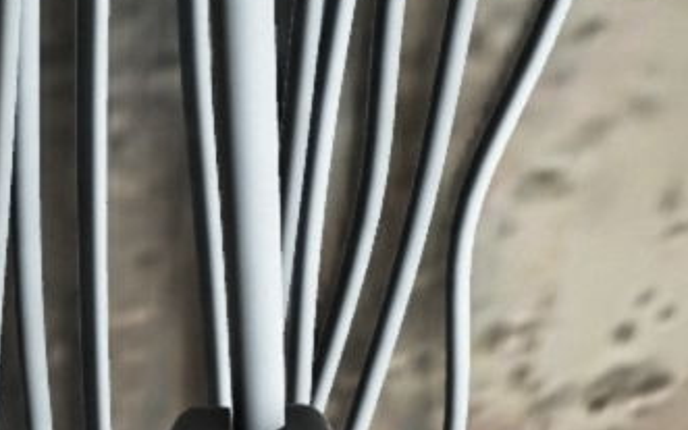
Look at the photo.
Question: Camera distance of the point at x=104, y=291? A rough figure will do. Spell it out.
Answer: Twenty centimetres.

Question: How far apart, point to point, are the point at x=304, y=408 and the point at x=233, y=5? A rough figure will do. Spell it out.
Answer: Four centimetres.

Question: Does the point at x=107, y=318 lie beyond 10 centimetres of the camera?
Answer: Yes.

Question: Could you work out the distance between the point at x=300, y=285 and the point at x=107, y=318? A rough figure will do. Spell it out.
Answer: Three centimetres.

